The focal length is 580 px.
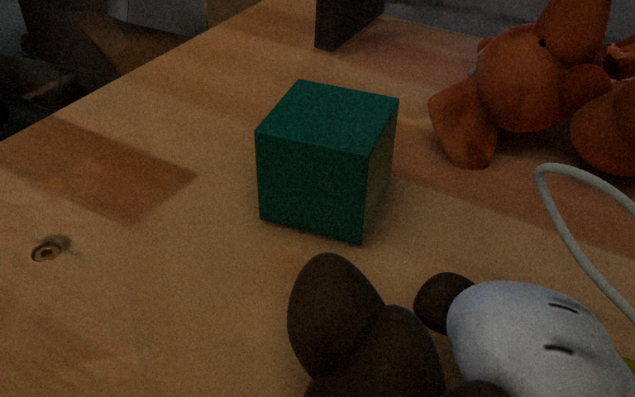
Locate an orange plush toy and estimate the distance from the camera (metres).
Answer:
(561, 45), 0.168 metres

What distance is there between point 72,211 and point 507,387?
0.127 metres

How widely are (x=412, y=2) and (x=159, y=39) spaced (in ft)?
2.825

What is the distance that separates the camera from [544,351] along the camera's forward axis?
8.1 centimetres

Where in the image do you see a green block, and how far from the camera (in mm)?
[341,167], 138 mm

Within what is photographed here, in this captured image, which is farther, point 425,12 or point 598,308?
point 425,12

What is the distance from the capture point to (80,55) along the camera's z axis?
3.788 ft

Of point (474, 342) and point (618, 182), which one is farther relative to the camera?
point (618, 182)

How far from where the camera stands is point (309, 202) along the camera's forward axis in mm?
149

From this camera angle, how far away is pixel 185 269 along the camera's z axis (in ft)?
0.478

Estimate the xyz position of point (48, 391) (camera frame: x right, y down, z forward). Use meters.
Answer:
(-0.055, 0.039, 0.119)

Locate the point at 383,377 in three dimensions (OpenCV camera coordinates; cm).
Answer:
(1.0, 2.6, 8.5)

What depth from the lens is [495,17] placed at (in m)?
0.249

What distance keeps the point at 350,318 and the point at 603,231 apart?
100mm

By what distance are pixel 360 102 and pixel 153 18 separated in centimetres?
100.9

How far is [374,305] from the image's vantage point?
0.318 feet

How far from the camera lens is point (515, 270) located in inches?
5.81

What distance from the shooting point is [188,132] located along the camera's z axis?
7.63 inches
